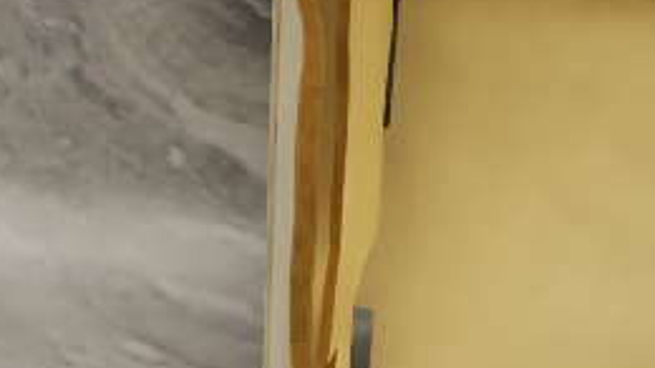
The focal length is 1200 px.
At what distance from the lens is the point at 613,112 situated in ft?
0.46

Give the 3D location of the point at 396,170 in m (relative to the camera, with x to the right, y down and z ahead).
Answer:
(0.009, -0.002, 0.149)

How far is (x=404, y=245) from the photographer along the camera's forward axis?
153 millimetres

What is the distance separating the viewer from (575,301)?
0.502 feet

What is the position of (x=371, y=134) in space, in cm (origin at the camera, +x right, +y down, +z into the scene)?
(0.5, -0.5, 12.7)

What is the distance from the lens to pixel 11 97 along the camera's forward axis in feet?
0.51

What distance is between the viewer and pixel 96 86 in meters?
0.15

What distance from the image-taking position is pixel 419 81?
0.14 m

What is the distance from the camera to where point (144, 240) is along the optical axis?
16.0 cm

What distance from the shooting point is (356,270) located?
4.84 inches

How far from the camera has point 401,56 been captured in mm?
143

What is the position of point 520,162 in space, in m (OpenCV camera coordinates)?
(0.023, -0.003, 0.146)
